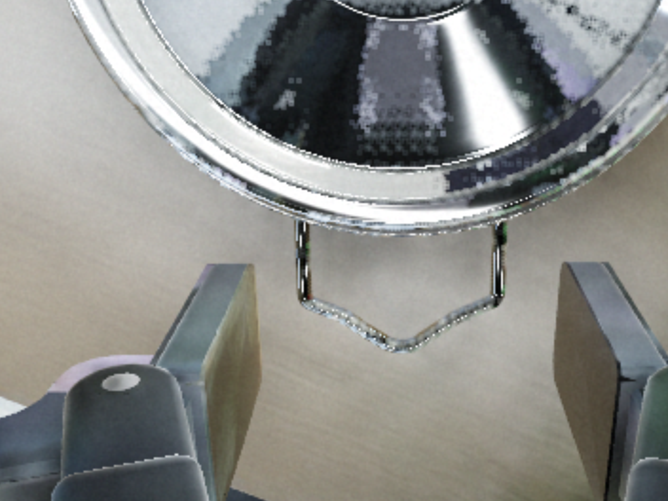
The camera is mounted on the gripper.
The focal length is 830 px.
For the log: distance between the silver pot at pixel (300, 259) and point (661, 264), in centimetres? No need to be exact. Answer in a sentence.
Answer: It's about 7 cm.
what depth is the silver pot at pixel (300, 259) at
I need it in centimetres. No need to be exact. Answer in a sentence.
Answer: I'd say 14 cm.
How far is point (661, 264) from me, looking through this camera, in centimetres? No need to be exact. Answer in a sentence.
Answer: The depth is 16 cm.
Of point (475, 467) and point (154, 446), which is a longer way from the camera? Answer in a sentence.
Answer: Point (475, 467) is farther.
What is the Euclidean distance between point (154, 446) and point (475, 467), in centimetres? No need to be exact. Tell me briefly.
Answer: Roughly 12 cm.
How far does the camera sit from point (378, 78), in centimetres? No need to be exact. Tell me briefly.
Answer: Around 12 cm.
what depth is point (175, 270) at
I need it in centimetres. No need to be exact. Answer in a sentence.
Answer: The depth is 17 cm.
